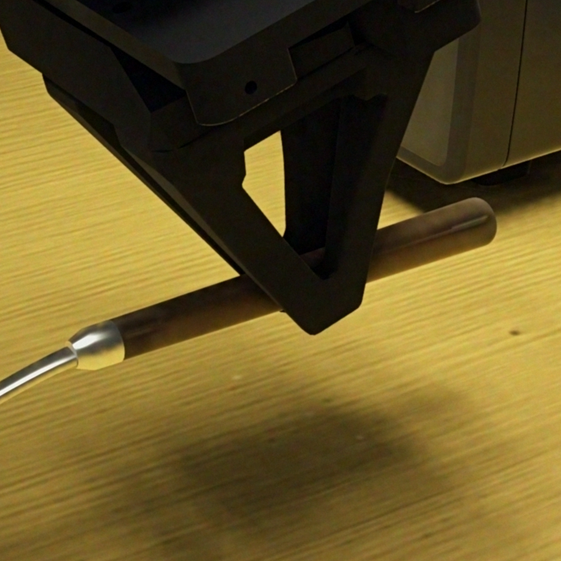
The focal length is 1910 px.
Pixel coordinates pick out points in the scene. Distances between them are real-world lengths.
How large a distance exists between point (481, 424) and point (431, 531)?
5.0 cm

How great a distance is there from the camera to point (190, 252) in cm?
56.9

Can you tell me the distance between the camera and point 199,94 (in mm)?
329

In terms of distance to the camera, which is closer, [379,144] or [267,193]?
[379,144]

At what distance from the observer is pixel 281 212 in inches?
23.36

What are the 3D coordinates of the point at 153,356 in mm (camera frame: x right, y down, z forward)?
(-34, 20, 514)

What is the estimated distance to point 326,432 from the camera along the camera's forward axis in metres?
0.480

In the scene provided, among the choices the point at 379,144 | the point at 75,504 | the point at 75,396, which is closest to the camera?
the point at 379,144

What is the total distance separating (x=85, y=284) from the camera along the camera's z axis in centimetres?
55.0

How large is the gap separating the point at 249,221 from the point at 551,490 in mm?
120

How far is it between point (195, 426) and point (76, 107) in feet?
0.403

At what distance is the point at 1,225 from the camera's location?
0.584 m

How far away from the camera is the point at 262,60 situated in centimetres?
33.0

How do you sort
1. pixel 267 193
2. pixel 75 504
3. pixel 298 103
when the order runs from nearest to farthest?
pixel 298 103
pixel 75 504
pixel 267 193

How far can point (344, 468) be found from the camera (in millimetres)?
466

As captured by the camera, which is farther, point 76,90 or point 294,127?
point 294,127

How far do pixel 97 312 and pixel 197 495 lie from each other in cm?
9.6

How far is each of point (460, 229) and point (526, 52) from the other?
0.133 m

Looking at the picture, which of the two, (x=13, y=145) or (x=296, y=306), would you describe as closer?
(x=296, y=306)

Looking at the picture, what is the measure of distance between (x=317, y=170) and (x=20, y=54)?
70 mm

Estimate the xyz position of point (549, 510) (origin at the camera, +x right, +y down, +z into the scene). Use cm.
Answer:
(6.4, 5.4, 45.0)

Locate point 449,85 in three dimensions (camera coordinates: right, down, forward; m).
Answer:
(0.049, -0.056, 0.551)

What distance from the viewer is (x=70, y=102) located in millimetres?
387
